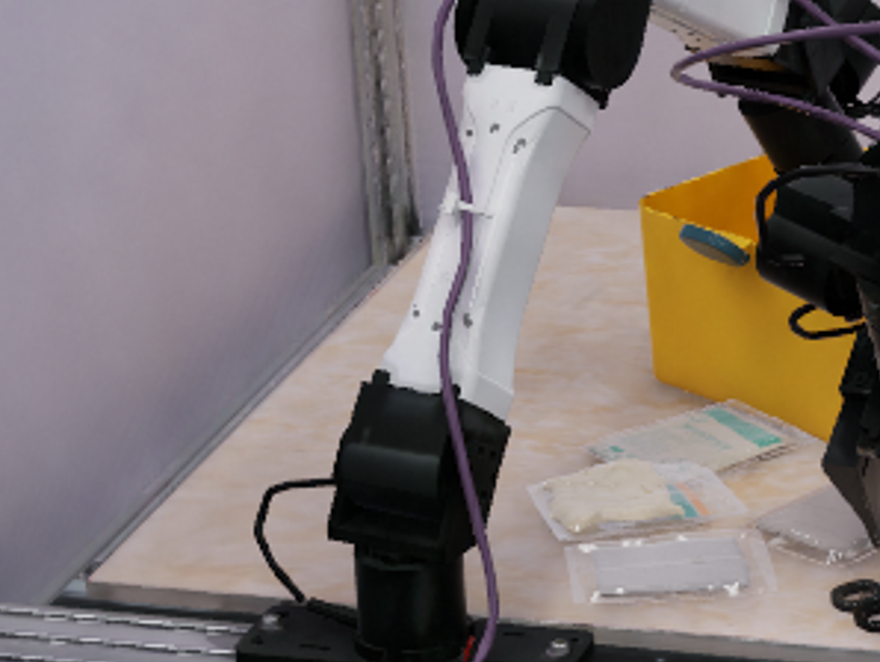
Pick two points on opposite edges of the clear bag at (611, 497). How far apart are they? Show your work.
Physical size ≈ 11.7 cm
Endpoints: (537, 508), (722, 483)
Size in the image = √((722 - 537)² + (508 - 483)²) = 187 px
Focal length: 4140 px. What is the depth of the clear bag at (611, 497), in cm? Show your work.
Distance from the camera = focal length · physical size / size in the image = 4140 · 11.7 / 187 = 259.0 cm
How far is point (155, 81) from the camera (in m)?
2.749
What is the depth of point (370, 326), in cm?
290.4
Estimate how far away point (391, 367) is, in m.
2.342
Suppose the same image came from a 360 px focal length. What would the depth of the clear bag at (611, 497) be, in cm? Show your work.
Distance from the camera = focal length · physical size / size in the image = 360 · 11.7 / 187 = 22.5 cm
